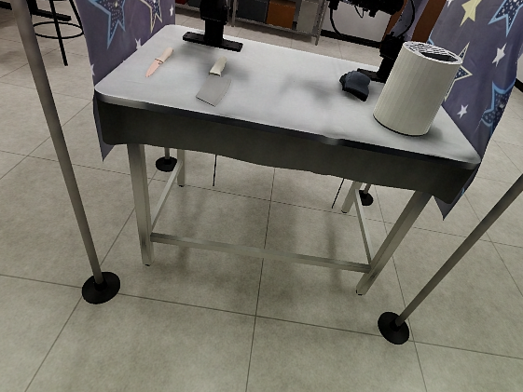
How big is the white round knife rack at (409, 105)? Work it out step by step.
True span ≈ 23.7 cm
Edge pixels: (396, 133), (435, 46)
Span in the image = √((435 − 396)² + (133 − 46)²) = 95 px
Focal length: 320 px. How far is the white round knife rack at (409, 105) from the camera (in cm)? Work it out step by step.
Distance = focal length × true span / span in the image = 320 × 23.7 / 95 = 79.8 cm
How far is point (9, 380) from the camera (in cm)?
88.7
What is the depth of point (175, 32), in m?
1.130
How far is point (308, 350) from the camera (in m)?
1.098
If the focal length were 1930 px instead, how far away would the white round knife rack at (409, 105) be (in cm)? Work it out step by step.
Distance = focal length × true span / span in the image = 1930 × 23.7 / 95 = 481.5 cm
